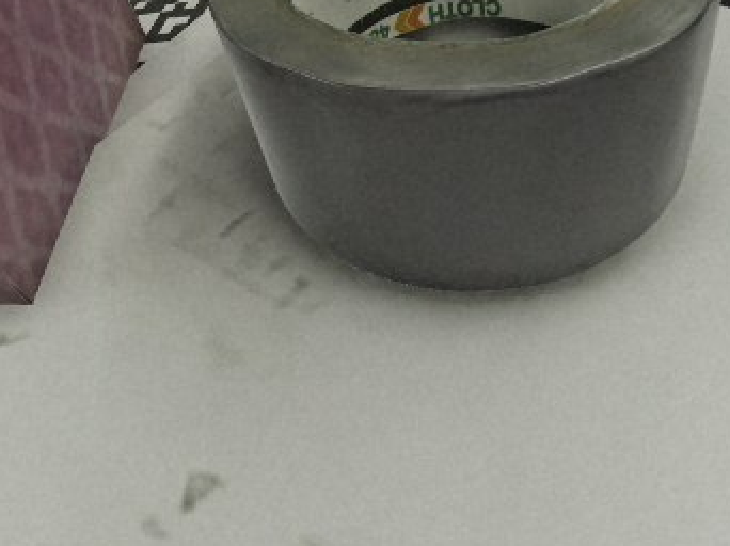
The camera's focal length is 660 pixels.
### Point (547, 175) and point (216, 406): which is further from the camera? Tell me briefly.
Between point (547, 175) and point (216, 406), the greater distance from the camera belongs to point (216, 406).

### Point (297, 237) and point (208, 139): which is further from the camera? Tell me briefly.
Between point (297, 237) and point (208, 139), the greater distance from the camera belongs to point (208, 139).

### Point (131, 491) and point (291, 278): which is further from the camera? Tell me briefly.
Between point (131, 491) and point (291, 278), the greater distance from the camera belongs to point (291, 278).

